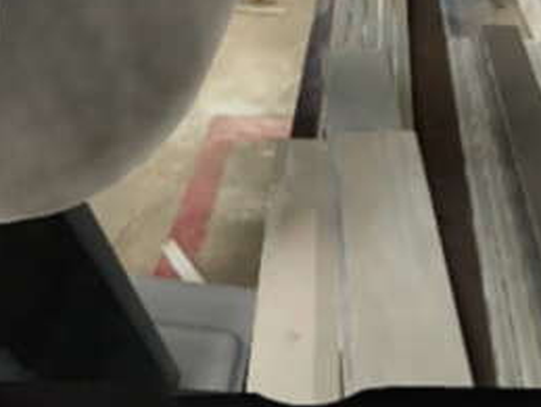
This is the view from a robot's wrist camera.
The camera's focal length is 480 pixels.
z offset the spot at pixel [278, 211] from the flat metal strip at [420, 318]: 5 cm
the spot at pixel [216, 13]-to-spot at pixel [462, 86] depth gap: 25 cm
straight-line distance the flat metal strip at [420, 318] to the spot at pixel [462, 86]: 20 cm
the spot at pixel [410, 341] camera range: 21 cm
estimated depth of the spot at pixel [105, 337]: 46 cm
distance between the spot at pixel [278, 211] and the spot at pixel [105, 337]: 27 cm
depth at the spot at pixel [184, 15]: 7 cm
